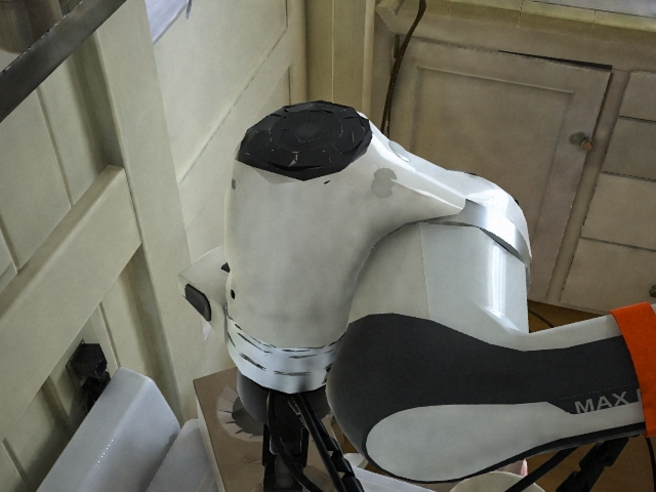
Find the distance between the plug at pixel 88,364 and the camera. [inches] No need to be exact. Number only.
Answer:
29
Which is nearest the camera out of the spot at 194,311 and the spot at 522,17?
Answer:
spot at 194,311
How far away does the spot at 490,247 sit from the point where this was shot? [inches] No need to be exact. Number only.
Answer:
16
